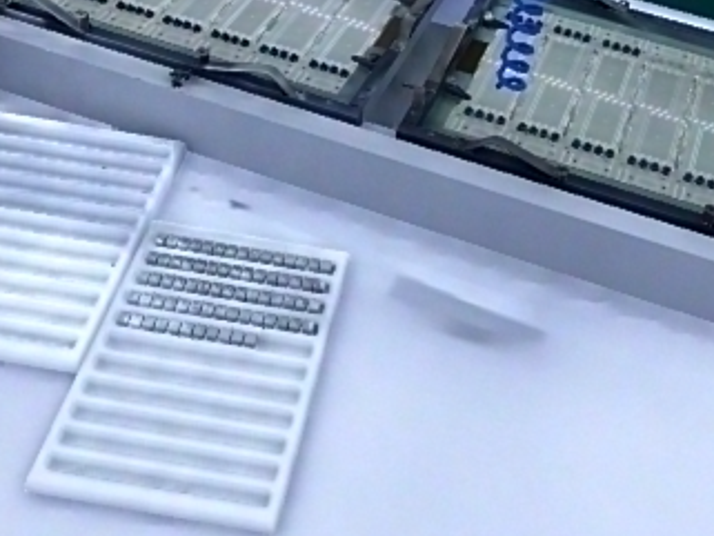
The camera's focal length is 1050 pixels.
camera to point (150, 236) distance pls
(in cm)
Somewhere near 77.8 centimetres.
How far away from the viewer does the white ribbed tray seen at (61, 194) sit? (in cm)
The depth is 81.1 centimetres.
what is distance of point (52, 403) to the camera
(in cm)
Depth: 69.8 centimetres.
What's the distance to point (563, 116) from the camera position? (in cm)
Around 81.4 centimetres.
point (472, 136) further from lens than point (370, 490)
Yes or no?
yes
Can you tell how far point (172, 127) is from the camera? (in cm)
It's roughly 84.2 centimetres from the lens.
